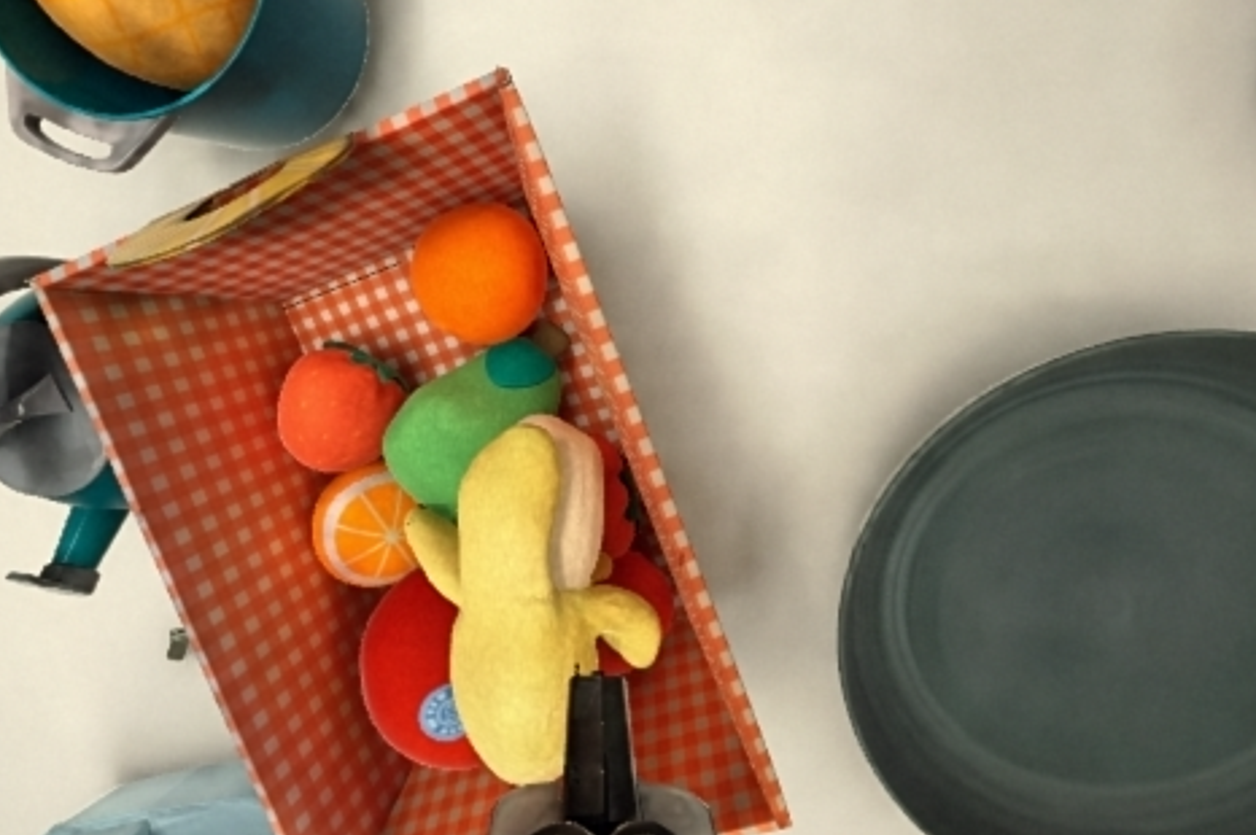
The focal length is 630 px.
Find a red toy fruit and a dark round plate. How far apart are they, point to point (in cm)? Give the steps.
Red toy fruit: at (335, 394), depth ≈ 24.9 cm
Dark round plate: at (1206, 553), depth ≈ 27.0 cm
Offset across the image ≈ 37.1 cm
Depth offset = 27.0 - 24.9 = 2.1 cm
Straight-line distance = √(offset across the image² + depth offset²) = √(37.1² + 2.1²) = 37.2 cm
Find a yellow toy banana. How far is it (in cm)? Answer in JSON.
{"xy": [556, 475], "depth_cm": 19.9}
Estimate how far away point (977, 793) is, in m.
0.291
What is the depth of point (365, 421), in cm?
25.3
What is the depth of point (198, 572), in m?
0.229
